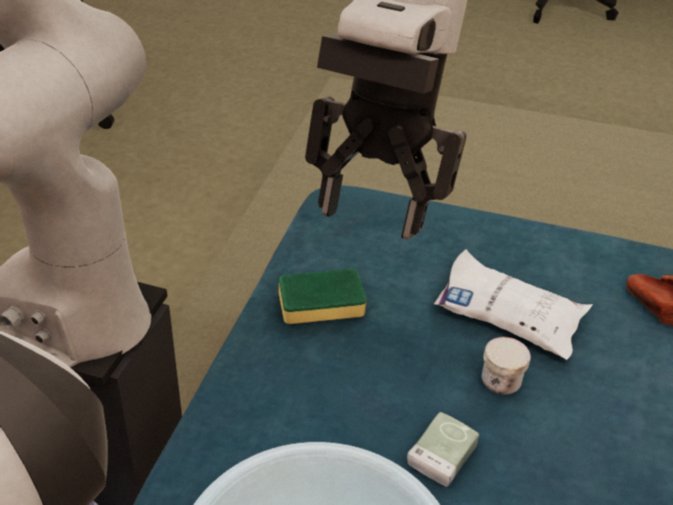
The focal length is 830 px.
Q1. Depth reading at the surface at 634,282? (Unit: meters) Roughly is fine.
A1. 1.16 meters

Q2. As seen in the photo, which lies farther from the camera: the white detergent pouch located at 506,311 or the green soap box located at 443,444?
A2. the white detergent pouch

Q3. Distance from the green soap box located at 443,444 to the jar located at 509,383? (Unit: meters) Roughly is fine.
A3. 0.13 meters

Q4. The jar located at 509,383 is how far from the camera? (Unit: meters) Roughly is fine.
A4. 1.00 meters

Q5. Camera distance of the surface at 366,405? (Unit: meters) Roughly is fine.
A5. 0.99 meters

